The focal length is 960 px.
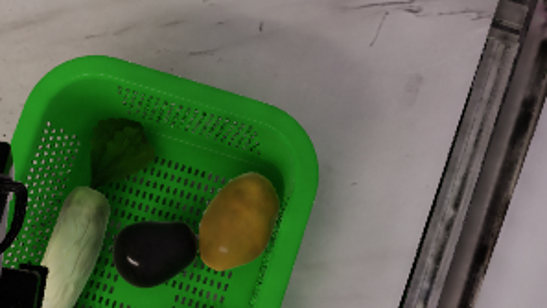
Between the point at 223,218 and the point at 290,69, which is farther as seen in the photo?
the point at 290,69

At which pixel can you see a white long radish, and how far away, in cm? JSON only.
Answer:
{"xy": [69, 248], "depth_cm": 85.3}

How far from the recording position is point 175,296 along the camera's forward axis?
0.89 m

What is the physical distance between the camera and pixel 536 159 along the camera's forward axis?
2.308 ft

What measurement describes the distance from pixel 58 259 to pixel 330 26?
33.2 centimetres

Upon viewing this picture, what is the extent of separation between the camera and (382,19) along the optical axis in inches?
36.03

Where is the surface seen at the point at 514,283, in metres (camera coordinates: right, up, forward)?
(0.149, -0.080, 0.589)

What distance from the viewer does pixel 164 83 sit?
2.689ft

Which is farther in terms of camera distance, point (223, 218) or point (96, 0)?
point (96, 0)

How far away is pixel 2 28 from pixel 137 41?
135 millimetres

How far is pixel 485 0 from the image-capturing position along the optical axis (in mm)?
908

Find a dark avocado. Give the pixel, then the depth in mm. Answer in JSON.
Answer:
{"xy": [166, 259], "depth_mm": 844}

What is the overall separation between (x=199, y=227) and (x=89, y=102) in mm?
152

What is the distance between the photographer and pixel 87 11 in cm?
94.5

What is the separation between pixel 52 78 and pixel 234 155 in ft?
0.59

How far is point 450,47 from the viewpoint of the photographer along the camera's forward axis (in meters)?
0.90

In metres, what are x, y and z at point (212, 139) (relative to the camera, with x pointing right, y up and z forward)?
(-0.056, 0.014, 0.890)

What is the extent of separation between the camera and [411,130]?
2.936 feet

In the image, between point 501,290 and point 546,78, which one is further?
point 546,78
